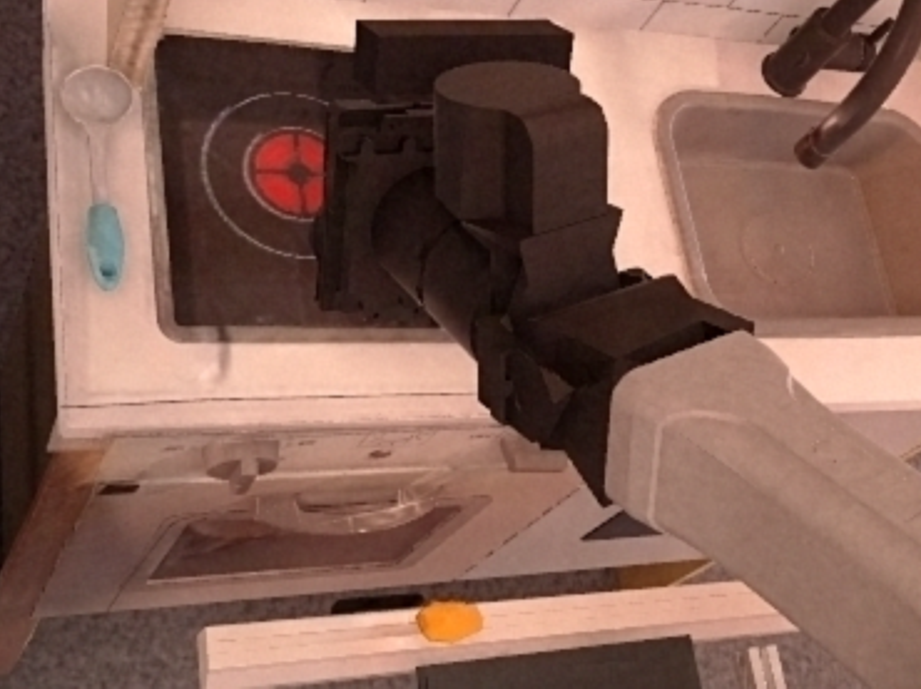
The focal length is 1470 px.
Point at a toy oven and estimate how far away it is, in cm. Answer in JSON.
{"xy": [389, 521], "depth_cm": 93.7}
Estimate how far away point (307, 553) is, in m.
1.069
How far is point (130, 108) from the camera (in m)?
0.808
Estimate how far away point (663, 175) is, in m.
0.967
